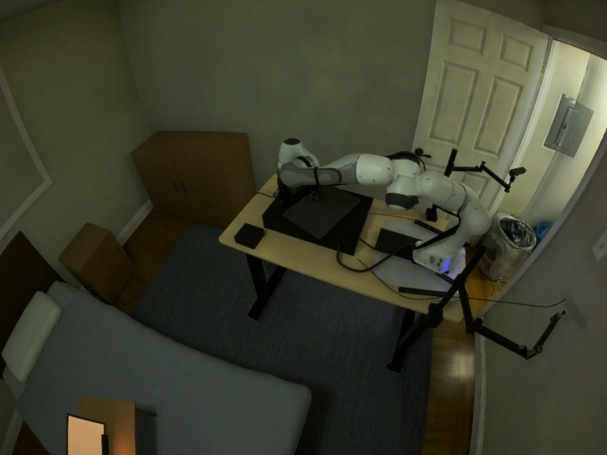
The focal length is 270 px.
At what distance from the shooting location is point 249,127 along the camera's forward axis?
221.8cm

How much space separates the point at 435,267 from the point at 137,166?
261.6 cm

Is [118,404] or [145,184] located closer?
[118,404]

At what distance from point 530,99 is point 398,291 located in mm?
1618

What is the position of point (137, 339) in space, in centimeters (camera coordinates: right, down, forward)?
(-93.3, 62.7, 121.8)

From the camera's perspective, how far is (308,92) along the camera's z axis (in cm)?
186.0

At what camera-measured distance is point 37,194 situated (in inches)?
52.74

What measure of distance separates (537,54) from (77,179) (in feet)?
11.822

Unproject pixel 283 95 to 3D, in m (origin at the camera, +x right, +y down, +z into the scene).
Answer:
(-0.158, -1.031, 1.932)

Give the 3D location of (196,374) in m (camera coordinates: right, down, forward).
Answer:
(-0.528, 0.727, 1.117)

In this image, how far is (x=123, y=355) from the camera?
3.747ft

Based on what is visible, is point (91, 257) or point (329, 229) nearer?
point (329, 229)

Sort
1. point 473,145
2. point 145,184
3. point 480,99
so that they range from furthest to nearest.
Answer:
1. point 145,184
2. point 473,145
3. point 480,99

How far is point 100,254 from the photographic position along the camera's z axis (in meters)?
1.735

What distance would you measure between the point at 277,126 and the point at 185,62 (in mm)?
1025

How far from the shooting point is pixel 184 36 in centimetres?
168.1

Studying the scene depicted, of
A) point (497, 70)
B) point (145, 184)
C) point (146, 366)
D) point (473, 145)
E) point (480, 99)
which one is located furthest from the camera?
point (145, 184)

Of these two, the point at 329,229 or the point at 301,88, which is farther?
the point at 301,88

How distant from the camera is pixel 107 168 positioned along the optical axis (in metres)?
2.059

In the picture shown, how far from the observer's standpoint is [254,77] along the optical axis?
1863 millimetres

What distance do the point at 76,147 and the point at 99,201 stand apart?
58.6cm

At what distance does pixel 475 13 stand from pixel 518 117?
0.776 meters

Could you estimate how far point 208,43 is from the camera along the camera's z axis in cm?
170.9
